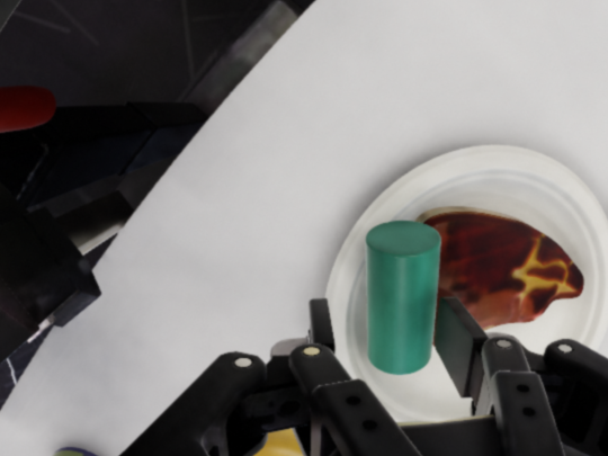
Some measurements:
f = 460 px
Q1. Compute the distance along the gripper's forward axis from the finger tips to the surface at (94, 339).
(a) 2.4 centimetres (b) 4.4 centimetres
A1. b

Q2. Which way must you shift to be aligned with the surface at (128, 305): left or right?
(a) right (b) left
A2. b

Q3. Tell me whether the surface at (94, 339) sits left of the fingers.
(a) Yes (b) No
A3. a

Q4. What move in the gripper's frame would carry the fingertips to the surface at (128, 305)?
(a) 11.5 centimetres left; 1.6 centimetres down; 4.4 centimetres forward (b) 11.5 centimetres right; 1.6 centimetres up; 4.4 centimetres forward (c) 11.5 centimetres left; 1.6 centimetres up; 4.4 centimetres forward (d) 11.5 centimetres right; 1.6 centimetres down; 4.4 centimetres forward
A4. a

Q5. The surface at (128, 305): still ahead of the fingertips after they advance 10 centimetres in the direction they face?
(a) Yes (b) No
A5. b

